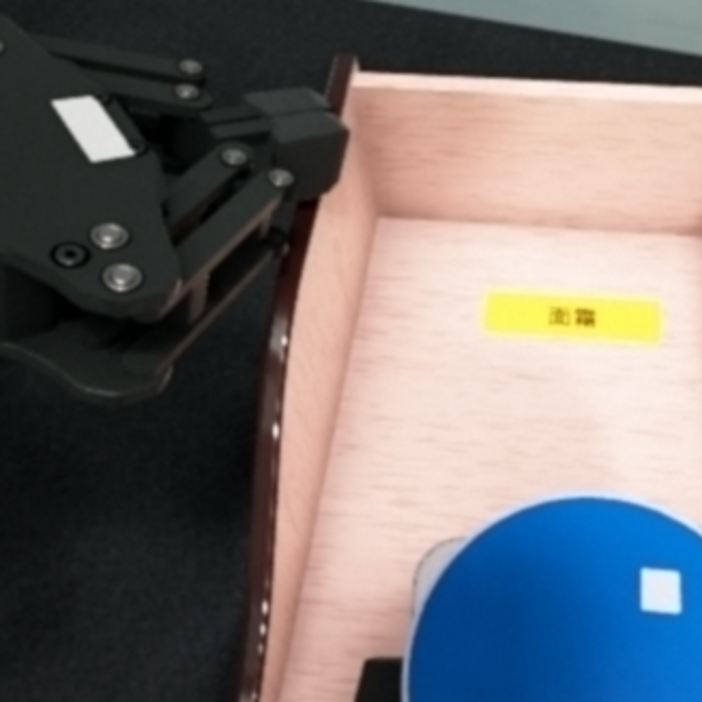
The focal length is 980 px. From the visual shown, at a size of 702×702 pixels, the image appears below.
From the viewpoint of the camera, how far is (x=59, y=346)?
177 mm

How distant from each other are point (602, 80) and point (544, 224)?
0.177 m

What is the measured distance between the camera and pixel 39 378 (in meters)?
0.383

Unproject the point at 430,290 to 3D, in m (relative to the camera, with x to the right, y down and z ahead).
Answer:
(0.022, -0.017, 0.272)

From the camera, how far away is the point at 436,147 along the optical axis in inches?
10.17

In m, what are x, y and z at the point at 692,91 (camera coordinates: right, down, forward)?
(0.084, -0.064, 0.228)

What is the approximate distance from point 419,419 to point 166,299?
0.106 metres

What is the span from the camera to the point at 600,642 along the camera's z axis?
13.6 cm

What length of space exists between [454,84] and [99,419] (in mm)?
196

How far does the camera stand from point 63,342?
0.178 m

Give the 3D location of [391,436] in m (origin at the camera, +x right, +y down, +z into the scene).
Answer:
(0.011, 0.022, 0.251)

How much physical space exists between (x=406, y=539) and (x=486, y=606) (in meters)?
0.096

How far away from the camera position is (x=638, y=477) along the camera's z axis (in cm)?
23.5

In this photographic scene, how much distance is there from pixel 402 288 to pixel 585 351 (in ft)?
0.177

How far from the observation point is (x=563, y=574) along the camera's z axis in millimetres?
142

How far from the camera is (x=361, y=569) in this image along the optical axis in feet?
0.771

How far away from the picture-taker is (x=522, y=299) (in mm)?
266
